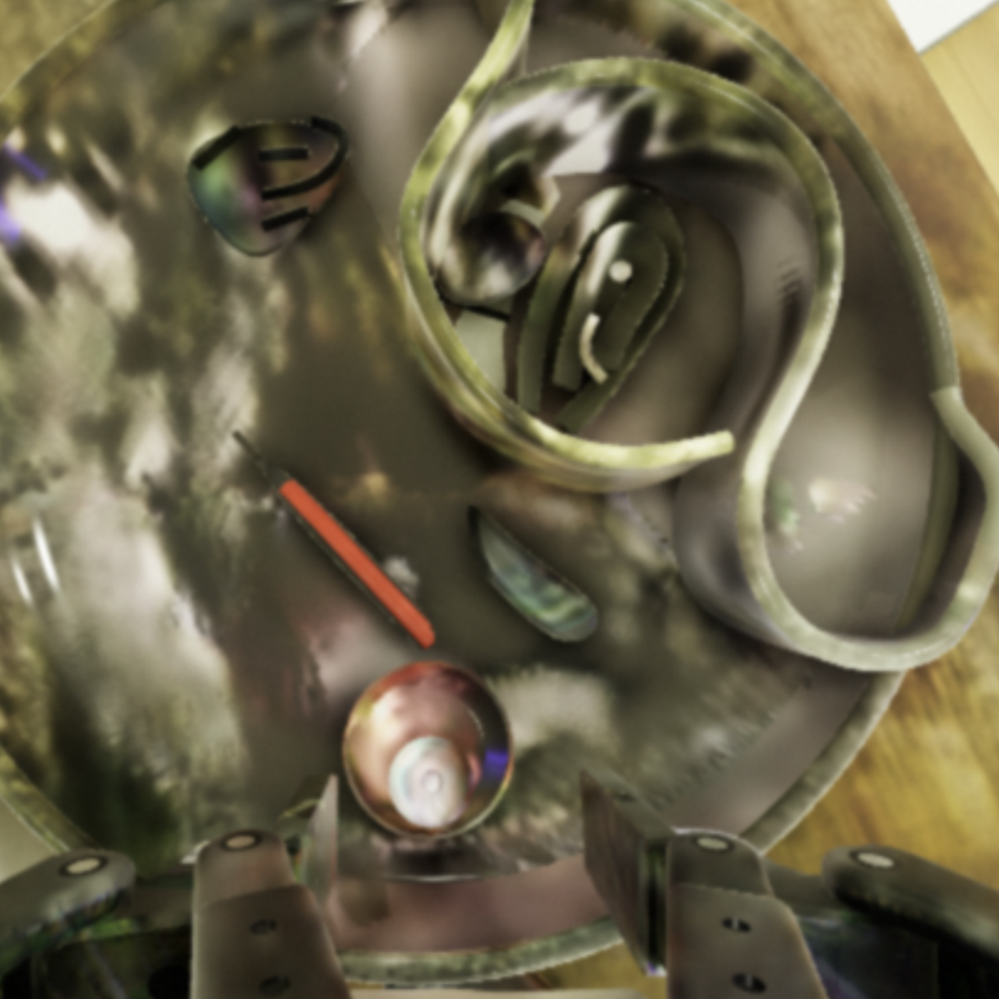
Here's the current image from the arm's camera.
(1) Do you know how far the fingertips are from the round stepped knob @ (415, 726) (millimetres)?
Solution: Roughly 32 mm
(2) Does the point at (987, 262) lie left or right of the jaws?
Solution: Right
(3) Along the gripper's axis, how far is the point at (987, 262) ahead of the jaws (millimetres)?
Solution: Roughly 53 mm
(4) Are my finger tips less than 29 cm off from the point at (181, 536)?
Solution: Yes
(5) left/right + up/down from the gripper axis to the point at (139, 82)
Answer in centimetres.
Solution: 8.9 cm to the left and 19.2 cm up
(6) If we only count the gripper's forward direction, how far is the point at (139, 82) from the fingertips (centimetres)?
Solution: Roughly 3.0 cm
